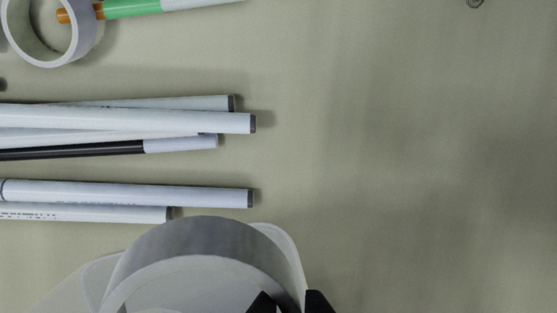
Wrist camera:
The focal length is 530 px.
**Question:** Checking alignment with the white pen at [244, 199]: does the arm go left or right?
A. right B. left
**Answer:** B

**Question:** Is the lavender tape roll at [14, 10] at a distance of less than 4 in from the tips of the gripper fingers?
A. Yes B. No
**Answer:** B

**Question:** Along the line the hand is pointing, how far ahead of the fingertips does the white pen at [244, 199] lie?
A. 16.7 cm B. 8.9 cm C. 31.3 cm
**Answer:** A

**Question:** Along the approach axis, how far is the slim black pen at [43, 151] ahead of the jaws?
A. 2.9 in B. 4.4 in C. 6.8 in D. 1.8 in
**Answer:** C

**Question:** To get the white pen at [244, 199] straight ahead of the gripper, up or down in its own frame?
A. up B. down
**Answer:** B

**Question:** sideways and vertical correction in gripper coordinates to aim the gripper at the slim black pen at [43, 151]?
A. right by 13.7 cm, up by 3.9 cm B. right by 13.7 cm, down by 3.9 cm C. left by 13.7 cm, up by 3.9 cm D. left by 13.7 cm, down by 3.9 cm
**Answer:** D

